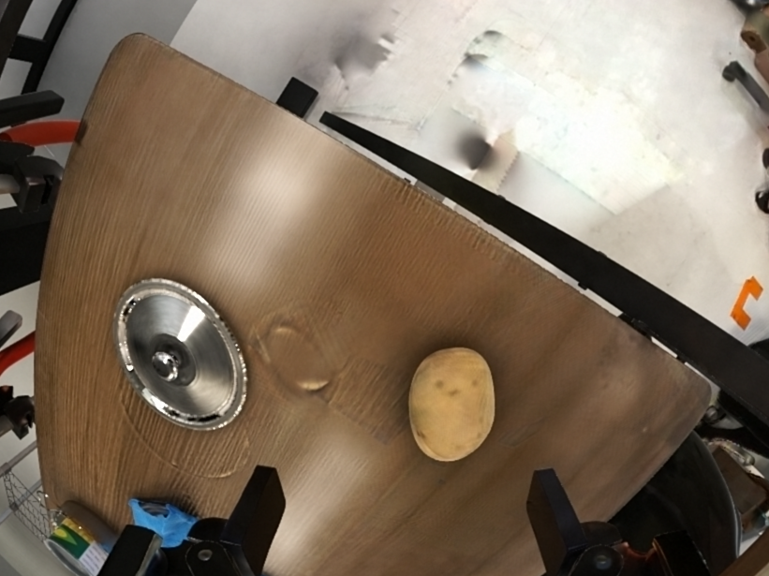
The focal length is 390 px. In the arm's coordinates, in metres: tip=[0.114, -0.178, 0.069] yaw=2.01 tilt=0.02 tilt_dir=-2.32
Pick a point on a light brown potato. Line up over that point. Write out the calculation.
Light brown potato: at (449, 432)
Spot straight below the gripper: (410, 403)
Error right in the image: about 0.017 m
Error up in the image: about -0.010 m
Image right, in the arm's axes = (cos(yaw), sin(yaw)) = (cos(2.01), sin(2.01)) = (-0.425, 0.905)
Image up, in the arm's axes = (-sin(yaw), cos(yaw)) = (-0.905, -0.425)
Move = error right * image right + error up * image up = 0.017 * (-0.425, 0.905) + (-0.010) * (-0.905, -0.425) = (0.002, 0.020) m
New position = tip + move = (0.114, -0.178) + (0.002, 0.020) = (0.116, -0.158) m
Distance to move = sqrt(0.002^2 + 0.020^2) = 0.02010 m
Lined up to begin with (within 0.02 m)? 0.02010 >= 0.02, so no
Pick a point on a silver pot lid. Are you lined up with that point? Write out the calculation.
Silver pot lid: at (198, 347)
Spot straight below the gripper: (410, 403)
Error right in the image: about -0.117 m
Error up in the image: about 0.012 m
Image right, in the arm's axes = (cos(yaw), sin(yaw)) = (cos(2.01), sin(2.01)) = (-0.425, 0.905)
Image up, in the arm's axes = (-sin(yaw), cos(yaw)) = (-0.905, -0.425)
Move = error right * image right + error up * image up = -0.117 * (-0.425, 0.905) + 0.012 * (-0.905, -0.425) = (0.039, -0.111) m
New position = tip + move = (0.114, -0.178) + (0.039, -0.111) = (0.153, -0.289) m
Distance to move = sqrt(0.039^2 + (-0.111)^2) = 0.118 m
Lined up (within 0.02 m)? 0.118 >= 0.02, so no
